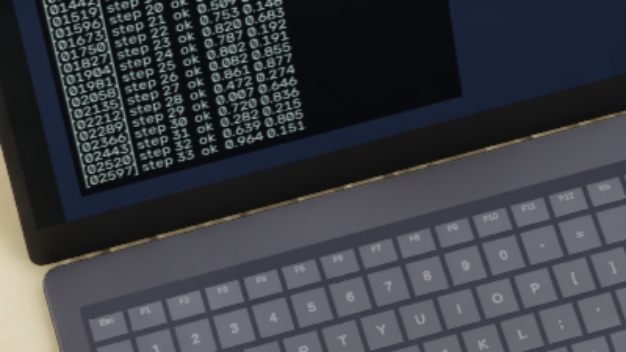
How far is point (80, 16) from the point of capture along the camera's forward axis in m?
1.353

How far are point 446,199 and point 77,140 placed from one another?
0.535 ft

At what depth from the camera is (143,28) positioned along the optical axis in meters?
1.364

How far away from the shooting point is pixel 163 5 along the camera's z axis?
1.360 m

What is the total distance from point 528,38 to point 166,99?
15.7cm

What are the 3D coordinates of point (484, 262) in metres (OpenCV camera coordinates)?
(0.073, 0.037, 1.412)

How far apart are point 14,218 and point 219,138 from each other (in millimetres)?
102

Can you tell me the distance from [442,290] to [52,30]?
20.1cm

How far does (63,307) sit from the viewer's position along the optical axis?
1.406m

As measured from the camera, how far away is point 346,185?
4.727 feet

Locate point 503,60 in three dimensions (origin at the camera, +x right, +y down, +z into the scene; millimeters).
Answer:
(81, -49, 1415)

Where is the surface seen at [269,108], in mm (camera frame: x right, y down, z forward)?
(-18, -28, 1401)

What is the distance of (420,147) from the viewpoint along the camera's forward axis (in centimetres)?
143.1

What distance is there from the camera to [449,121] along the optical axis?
1.427 metres

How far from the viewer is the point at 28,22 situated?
134.9 centimetres

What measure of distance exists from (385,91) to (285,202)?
0.229 feet

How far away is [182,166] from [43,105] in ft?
0.231

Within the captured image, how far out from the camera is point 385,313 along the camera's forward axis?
4.598 feet
